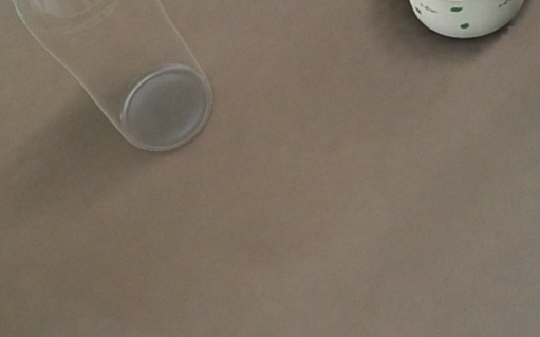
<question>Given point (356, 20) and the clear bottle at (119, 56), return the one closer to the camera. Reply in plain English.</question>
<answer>The clear bottle at (119, 56) is closest.</answer>
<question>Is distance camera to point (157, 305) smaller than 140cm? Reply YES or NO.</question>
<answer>YES</answer>
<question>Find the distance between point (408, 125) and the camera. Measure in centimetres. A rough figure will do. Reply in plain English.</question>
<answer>71cm, roughly.</answer>
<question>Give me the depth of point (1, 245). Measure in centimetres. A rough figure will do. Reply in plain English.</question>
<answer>The camera is 75cm from point (1, 245).</answer>
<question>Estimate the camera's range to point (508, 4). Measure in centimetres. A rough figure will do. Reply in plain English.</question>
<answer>Approximately 69cm.</answer>
